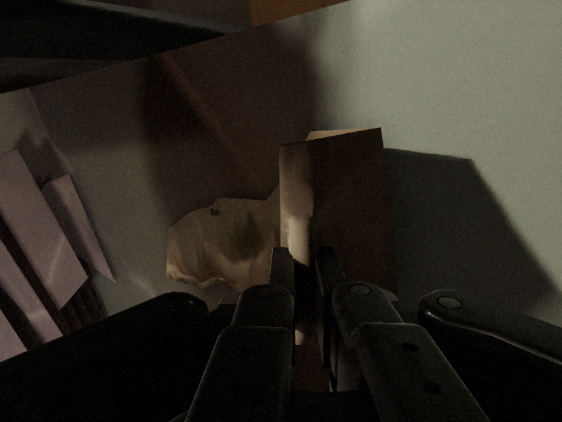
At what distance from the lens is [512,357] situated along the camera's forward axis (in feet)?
0.233

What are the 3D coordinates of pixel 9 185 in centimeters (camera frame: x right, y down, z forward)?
(-21.2, -2.0, 31.3)

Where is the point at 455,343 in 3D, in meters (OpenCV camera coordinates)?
(0.035, 0.027, 0.080)

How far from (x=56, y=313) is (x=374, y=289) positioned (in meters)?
0.346

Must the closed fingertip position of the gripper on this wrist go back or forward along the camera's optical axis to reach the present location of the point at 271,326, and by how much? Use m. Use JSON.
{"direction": "back", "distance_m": 0.062}

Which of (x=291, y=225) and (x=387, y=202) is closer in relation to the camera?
(x=291, y=225)

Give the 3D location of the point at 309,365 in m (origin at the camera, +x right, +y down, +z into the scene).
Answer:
(0.011, 0.060, 0.155)

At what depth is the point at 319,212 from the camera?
135 mm

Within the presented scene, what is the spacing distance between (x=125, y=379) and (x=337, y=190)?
90 millimetres

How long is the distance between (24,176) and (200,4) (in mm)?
738

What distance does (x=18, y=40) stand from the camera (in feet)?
1.132

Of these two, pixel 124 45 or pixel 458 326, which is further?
pixel 124 45

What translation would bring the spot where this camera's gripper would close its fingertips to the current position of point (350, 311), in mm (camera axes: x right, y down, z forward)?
(6, -2, -58)

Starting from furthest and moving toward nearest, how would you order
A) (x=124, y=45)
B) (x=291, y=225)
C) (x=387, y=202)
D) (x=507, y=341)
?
(x=124, y=45) > (x=387, y=202) > (x=291, y=225) > (x=507, y=341)

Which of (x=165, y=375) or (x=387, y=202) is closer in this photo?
(x=165, y=375)

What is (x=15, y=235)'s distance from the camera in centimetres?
31.7

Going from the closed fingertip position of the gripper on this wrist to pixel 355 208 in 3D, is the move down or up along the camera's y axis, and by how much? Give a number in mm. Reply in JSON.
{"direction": "up", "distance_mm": 23}

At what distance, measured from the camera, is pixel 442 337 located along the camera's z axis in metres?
0.081

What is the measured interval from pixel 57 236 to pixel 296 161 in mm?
271

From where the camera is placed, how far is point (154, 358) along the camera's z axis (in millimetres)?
83

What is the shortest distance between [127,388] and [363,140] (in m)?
0.112

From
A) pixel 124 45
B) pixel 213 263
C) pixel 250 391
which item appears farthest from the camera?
pixel 124 45

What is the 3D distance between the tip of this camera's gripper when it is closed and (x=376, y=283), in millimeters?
42

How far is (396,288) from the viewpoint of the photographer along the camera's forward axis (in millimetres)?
169

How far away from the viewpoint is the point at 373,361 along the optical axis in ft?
0.187

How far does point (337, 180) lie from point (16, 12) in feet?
1.600

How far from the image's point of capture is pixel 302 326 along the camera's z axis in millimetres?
126
